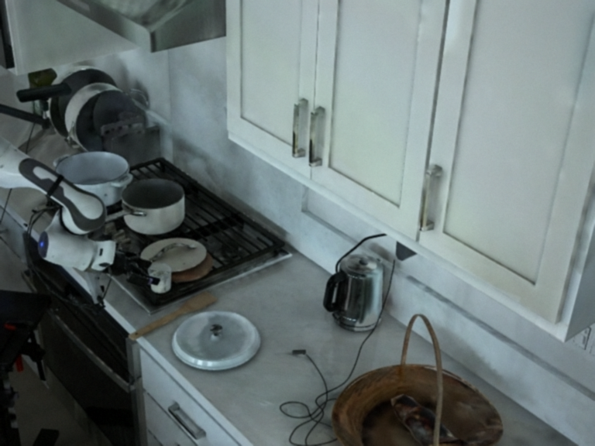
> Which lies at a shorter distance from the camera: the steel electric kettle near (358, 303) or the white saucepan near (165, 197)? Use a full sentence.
Looking at the steel electric kettle near (358, 303) and the white saucepan near (165, 197), the camera sits closer to the steel electric kettle.
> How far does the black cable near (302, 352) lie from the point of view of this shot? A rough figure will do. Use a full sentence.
The black cable near (302, 352) is at a depth of 8 ft.
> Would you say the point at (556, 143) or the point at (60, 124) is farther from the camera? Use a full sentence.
Of the point at (556, 143) and the point at (60, 124), the one farther from the camera is the point at (60, 124).
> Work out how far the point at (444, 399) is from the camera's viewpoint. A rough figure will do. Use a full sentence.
The camera sees the point at (444, 399) at a depth of 7 ft.
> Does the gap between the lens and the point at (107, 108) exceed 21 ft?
no
